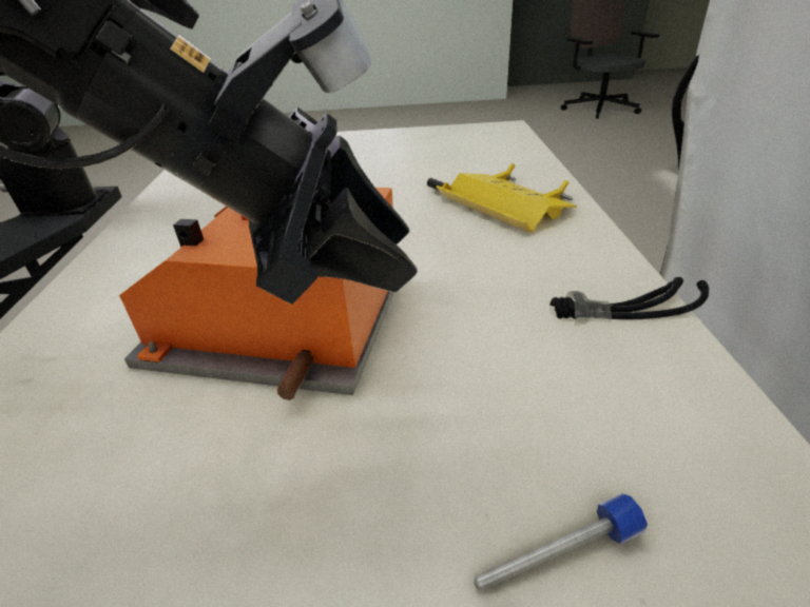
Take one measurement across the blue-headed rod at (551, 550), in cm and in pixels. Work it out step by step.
True span ~ 10.8 cm
Edges: (475, 586), (641, 509)
Span in the image = sqrt((641 - 475)**2 + (586 - 509)**2) = 183 px
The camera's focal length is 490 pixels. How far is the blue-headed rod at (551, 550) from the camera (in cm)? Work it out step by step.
Depth = focal length * true span / span in the image = 490 * 10.8 / 183 = 28.9 cm
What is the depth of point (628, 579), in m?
0.282
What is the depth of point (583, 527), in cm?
29.5
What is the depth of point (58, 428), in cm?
39.8
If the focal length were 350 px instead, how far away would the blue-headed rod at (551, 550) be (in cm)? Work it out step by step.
Depth = focal length * true span / span in the image = 350 * 10.8 / 183 = 20.7 cm
